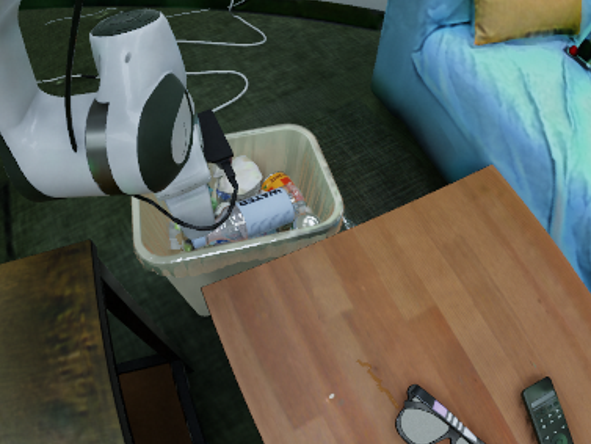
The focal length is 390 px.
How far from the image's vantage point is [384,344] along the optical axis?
0.397 meters

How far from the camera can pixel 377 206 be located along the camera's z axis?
1.052 meters

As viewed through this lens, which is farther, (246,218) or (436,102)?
(436,102)

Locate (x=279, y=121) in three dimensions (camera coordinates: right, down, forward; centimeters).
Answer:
(-5.0, -32.0, 121.1)

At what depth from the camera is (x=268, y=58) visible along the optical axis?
1.397 metres

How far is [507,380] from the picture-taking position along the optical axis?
37.2cm

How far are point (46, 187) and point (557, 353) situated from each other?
0.581 meters

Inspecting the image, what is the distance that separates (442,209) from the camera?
0.492 metres

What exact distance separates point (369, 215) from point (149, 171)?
2.650 ft

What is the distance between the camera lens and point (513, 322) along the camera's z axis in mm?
409

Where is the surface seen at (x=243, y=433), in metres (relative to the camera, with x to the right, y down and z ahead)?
(-0.104, 0.447, 0.732)

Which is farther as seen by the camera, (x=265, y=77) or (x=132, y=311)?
(x=265, y=77)

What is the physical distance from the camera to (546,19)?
77.0 cm

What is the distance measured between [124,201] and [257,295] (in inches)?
29.77

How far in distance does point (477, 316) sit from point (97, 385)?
398 millimetres

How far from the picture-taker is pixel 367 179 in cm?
110.0

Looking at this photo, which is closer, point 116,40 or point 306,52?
point 116,40

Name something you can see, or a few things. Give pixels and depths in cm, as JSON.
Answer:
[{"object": "black sunglasses", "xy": [427, 418], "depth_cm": 35.0}]
